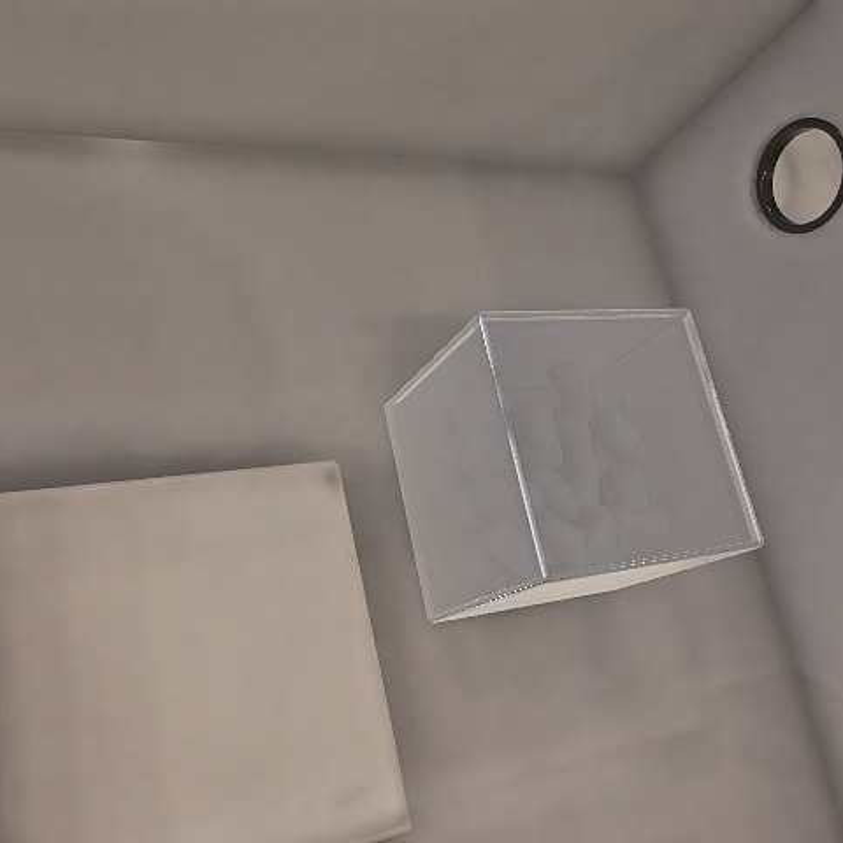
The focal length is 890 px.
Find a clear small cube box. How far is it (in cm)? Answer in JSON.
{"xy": [633, 469], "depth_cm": 14.0}
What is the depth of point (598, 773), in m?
0.166
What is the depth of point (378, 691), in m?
0.129
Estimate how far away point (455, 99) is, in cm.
18.2
